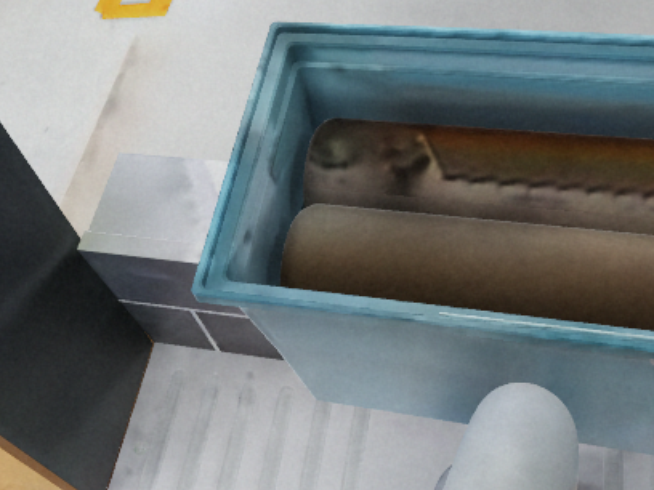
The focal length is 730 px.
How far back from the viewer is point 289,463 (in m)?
0.33

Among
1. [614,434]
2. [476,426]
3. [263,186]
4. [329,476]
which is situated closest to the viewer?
[476,426]

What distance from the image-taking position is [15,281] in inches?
9.79

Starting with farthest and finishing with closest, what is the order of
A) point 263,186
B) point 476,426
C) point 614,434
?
point 614,434
point 263,186
point 476,426

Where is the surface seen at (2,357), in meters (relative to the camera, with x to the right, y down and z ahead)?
(-0.111, 0.039, 0.246)

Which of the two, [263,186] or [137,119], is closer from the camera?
[263,186]

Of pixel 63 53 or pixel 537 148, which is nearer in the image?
pixel 537 148

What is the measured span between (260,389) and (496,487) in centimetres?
24.8

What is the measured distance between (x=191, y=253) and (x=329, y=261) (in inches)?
3.43

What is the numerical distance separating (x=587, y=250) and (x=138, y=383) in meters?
0.23

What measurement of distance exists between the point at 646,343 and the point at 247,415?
0.22 meters

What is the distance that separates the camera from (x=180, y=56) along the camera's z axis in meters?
1.30

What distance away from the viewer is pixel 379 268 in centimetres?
20.7

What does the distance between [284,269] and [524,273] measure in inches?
2.67

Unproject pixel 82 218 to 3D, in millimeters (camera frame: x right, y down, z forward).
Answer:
(-388, -42, 1142)

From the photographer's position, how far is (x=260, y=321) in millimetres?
211

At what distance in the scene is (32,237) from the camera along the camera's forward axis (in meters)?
0.26

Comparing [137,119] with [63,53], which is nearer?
[137,119]

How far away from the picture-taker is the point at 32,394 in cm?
26.7

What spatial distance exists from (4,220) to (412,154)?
0.14 meters

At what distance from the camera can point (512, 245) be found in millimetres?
205

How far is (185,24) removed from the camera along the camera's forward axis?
4.413 feet

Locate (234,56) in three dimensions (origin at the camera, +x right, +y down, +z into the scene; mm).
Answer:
(-165, -337, 1286)
